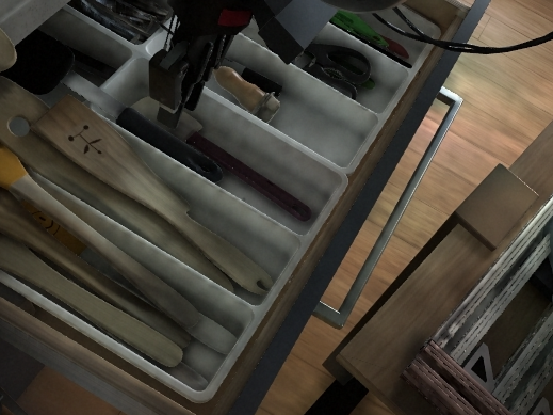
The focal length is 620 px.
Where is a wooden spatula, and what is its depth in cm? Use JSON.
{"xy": [81, 138], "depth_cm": 61.7}
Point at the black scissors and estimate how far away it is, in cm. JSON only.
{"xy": [321, 49], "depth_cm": 78.8}
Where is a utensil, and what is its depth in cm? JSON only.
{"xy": [155, 291], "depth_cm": 58.7}
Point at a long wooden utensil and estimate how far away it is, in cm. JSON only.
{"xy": [7, 203], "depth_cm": 56.9}
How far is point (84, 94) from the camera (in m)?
0.645
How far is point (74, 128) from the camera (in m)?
0.618
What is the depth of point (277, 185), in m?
0.705
